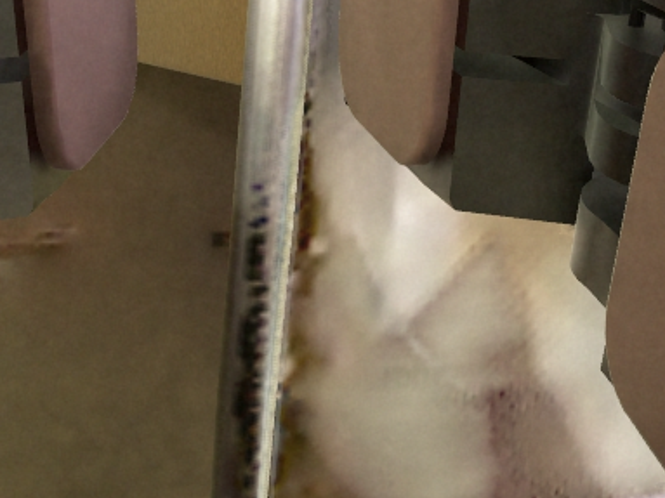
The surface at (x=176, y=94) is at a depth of 109.3 cm.
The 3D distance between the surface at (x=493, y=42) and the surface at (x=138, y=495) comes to 113.7 cm.
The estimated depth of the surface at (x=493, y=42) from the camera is 10.8 cm.
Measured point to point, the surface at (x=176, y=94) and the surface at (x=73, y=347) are 29.3 cm apart.
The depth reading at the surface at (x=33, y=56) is 10.6 cm.
